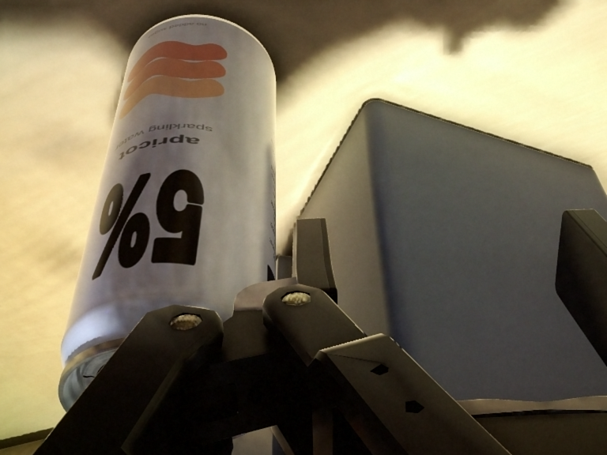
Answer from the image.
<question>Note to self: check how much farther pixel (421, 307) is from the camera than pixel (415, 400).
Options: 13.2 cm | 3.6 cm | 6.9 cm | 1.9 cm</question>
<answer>13.2 cm</answer>
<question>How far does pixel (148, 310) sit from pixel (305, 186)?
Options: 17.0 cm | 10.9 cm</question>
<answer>17.0 cm</answer>
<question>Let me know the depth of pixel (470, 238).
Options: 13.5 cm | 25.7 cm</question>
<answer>25.7 cm</answer>
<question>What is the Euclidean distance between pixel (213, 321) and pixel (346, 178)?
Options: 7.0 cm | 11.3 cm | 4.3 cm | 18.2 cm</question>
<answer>18.2 cm</answer>
